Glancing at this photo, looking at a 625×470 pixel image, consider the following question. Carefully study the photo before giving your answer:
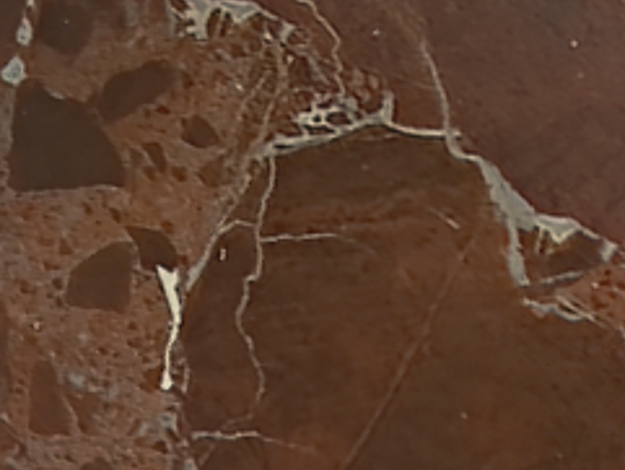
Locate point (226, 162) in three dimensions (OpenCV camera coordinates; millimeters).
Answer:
(-18, -16, 296)

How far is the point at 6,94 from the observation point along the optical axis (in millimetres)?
308

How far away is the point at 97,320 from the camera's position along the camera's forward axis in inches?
11.55

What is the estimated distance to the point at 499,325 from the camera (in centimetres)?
27.7

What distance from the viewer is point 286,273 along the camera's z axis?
0.29 metres

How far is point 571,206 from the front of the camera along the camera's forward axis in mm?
280

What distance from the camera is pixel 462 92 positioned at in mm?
290

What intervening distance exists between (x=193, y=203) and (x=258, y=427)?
5.2cm

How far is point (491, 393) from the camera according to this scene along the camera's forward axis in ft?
0.90

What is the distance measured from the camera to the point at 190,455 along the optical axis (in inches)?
11.16

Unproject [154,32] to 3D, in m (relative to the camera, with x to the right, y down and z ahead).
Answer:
(-0.035, -0.046, 0.305)

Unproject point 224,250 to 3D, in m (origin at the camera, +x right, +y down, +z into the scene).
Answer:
(-0.019, 0.004, 0.292)

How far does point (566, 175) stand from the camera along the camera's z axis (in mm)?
282
